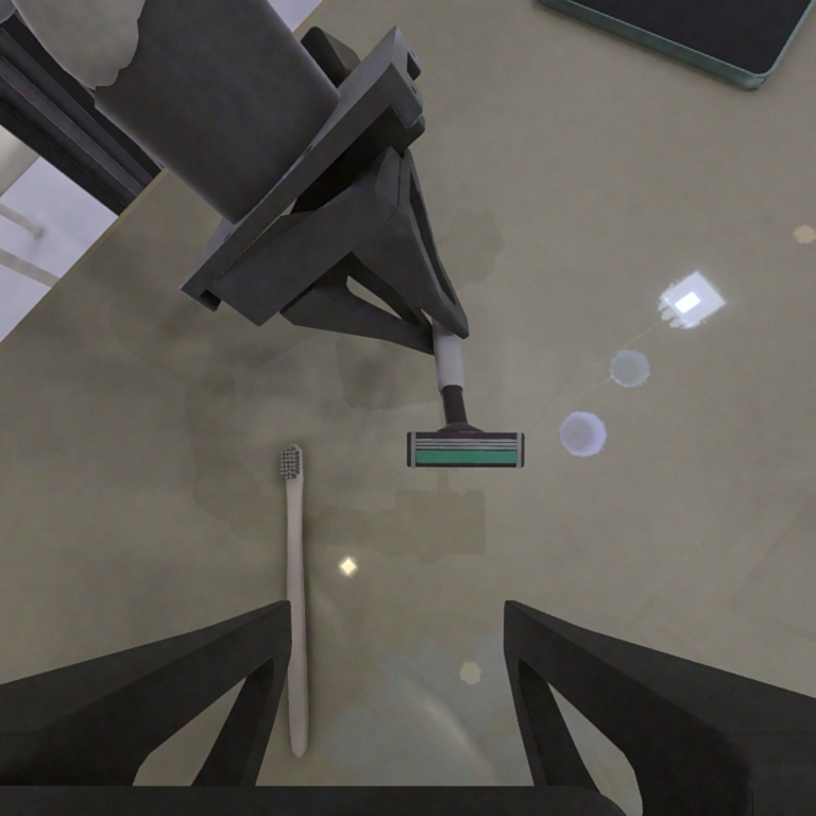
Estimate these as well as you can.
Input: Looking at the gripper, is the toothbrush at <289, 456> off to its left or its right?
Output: left
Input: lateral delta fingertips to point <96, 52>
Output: left 2.8 inches
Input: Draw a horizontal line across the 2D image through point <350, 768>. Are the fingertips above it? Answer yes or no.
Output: yes
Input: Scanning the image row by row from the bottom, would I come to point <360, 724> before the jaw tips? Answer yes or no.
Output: yes
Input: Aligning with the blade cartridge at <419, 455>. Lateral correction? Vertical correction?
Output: right 0.2 inches / up 1.5 inches
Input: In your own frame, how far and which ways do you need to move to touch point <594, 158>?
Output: right 5.0 inches / up 8.0 inches / forward 7.8 inches
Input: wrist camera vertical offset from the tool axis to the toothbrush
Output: up 0.5 inches
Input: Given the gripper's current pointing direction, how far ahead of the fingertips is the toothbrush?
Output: around 6.0 inches
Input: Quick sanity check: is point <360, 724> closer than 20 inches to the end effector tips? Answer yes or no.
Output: yes
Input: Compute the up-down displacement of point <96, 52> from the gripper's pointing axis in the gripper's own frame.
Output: up 5.6 inches
